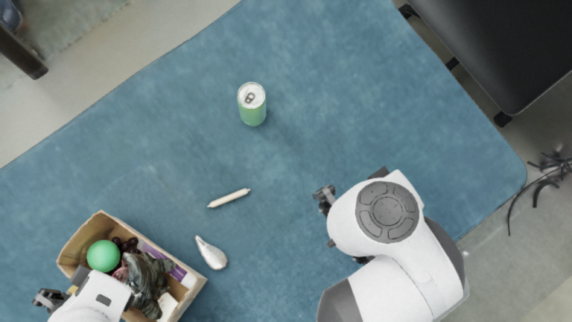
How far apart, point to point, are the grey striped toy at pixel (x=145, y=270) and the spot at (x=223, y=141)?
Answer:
0.33 meters.
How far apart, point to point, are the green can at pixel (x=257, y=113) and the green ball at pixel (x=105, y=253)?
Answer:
0.40 meters.
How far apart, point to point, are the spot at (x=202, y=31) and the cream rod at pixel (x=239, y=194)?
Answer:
0.38 meters.
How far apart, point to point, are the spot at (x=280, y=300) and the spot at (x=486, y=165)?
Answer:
0.54 meters.
